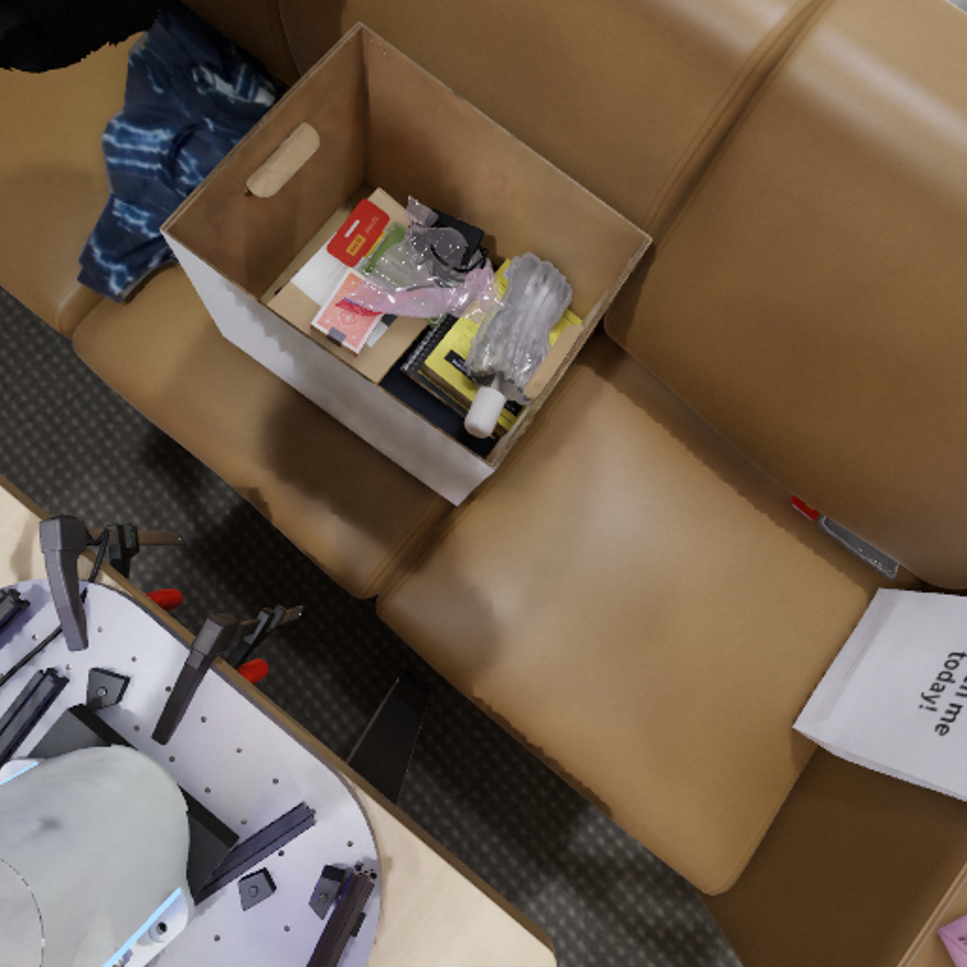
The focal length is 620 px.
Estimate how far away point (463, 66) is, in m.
0.682
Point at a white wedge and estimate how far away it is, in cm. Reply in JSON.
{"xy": [928, 663], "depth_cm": 72.0}
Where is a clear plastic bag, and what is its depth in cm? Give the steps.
Position in the image: (450, 251)
Endpoints: (382, 255), (492, 307)
Size in pixels = √((492 - 382)² + (307 - 255)²) = 122 px
Physical size ≈ 14.7 cm
Depth = focal length · physical size / size in pixels = 620 · 14.7 / 122 = 74.7 cm
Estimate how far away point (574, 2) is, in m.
0.572
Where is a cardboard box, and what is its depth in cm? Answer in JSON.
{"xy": [345, 130], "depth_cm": 76.5}
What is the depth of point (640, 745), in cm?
78.8
